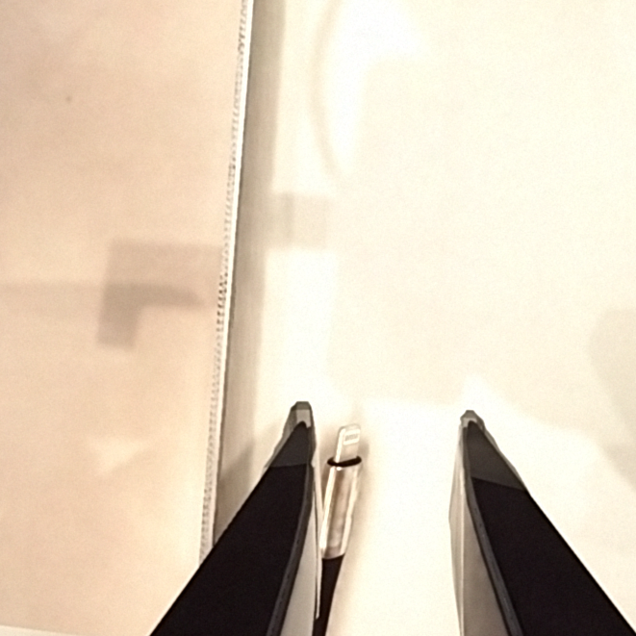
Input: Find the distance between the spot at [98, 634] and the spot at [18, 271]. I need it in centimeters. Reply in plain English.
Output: The spot at [98, 634] and the spot at [18, 271] are 7.2 centimeters apart.
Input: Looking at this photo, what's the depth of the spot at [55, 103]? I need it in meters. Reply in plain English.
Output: The spot at [55, 103] has a depth from the camera of 0.163 meters.
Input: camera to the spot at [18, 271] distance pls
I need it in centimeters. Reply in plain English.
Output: Relative to the camera, the spot at [18, 271] sits at a depth of 16.6 centimeters.
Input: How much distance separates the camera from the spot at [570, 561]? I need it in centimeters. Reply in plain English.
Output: The spot at [570, 561] appears at a camera distance of 8.8 centimeters.
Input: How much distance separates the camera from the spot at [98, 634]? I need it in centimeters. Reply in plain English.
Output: The range from the camera to the spot at [98, 634] is 16.9 centimeters.
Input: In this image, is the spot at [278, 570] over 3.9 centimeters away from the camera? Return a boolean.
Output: True
